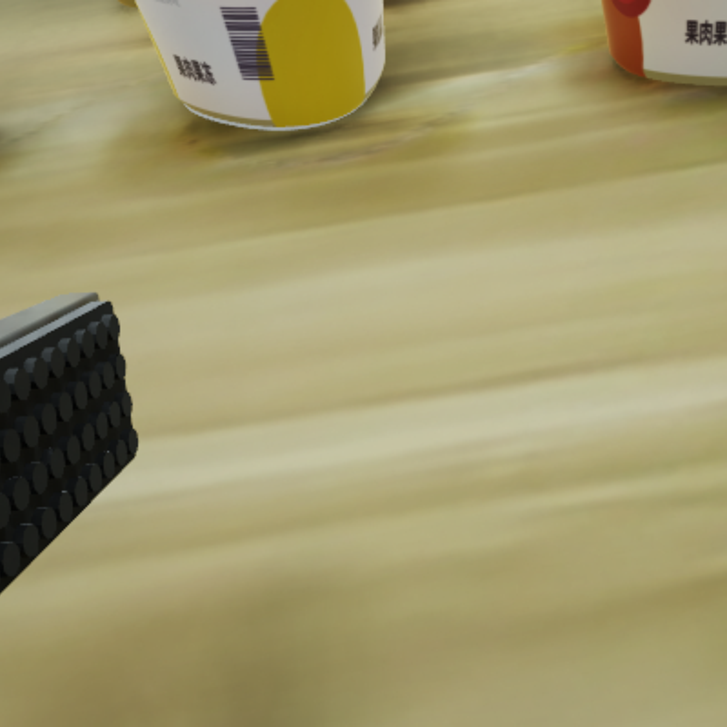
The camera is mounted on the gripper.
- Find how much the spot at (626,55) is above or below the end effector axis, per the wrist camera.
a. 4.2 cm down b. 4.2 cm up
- b. 4.2 cm up
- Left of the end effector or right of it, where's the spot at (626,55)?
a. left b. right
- b. right
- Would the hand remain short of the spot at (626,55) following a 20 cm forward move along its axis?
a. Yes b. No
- b. No
